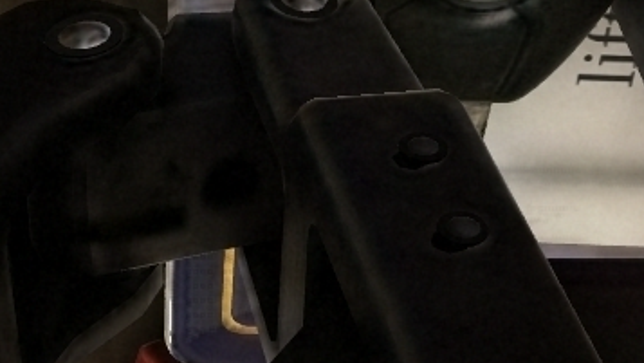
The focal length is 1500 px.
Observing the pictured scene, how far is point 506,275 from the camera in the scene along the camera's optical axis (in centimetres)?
9.1

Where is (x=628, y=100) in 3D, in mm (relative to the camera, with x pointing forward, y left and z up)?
(233, -47, 13)

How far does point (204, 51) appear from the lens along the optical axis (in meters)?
0.13

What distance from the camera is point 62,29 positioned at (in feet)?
0.39

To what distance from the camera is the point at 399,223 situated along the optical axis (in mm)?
94

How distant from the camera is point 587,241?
0.23m

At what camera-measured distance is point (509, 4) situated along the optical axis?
168 millimetres

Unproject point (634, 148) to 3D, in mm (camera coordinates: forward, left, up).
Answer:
(239, -49, 5)

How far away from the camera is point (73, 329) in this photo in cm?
12.4

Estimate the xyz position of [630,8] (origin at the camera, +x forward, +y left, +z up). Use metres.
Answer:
(0.169, -0.034, 0.019)

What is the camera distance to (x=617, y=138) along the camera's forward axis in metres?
0.24

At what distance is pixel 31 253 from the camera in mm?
131
